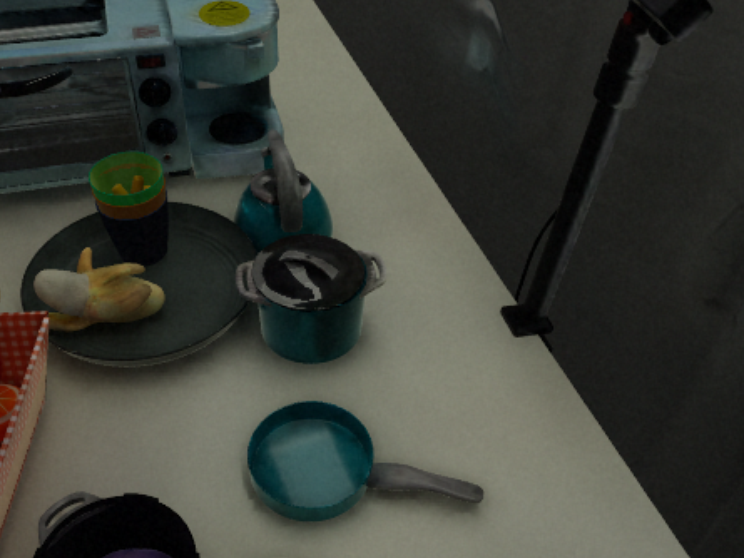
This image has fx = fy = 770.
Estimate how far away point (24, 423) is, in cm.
66.3
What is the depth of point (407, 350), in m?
0.822
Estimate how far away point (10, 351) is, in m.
0.721
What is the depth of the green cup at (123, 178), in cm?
85.2
